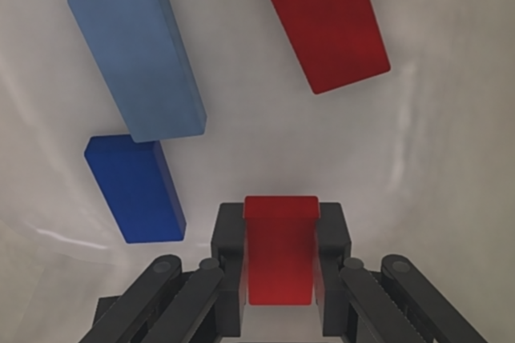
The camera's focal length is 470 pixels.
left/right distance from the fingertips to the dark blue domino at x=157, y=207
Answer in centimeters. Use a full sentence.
The lateral shift required before the jaws line up with the dark blue domino at x=157, y=207 is 3.8 cm left.

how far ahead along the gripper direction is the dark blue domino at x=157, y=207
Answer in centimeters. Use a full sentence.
Measured along the approach axis, the fingertips are short of the dark blue domino at x=157, y=207 by 1.3 cm.

